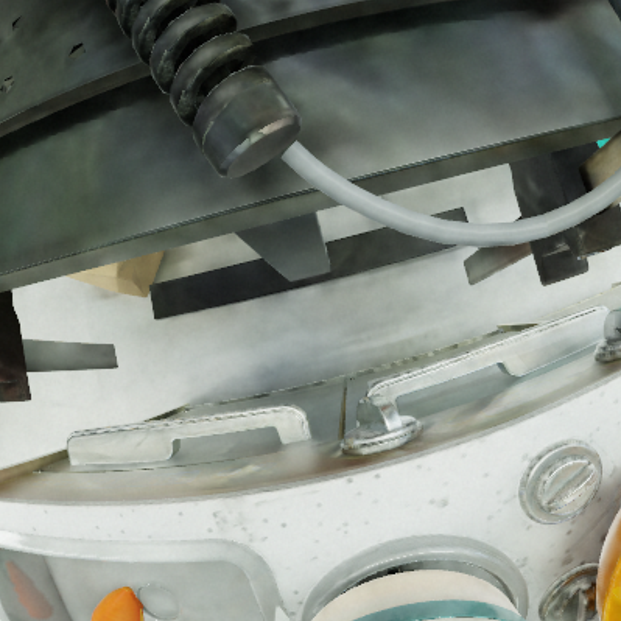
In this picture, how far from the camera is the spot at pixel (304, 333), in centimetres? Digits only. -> 80.1
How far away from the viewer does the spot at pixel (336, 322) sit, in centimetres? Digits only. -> 79.7
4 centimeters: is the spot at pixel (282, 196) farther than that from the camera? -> yep
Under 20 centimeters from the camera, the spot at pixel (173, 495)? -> nope
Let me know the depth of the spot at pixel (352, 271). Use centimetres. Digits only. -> 73.4
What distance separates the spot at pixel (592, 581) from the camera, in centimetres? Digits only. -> 19.9
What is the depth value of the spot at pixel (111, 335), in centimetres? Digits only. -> 83.4
